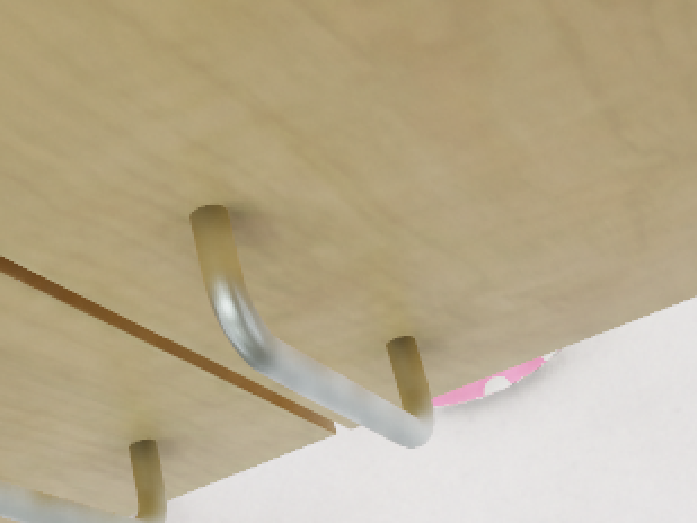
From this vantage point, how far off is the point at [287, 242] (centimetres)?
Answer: Approx. 31 cm
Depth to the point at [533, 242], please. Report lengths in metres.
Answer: Approx. 0.34 m
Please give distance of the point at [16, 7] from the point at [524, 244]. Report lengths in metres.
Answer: Approx. 0.16 m
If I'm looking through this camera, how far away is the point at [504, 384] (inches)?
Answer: Approx. 29 in
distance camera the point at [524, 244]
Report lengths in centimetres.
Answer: Approx. 34 cm
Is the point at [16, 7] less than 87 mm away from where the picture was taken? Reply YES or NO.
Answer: NO
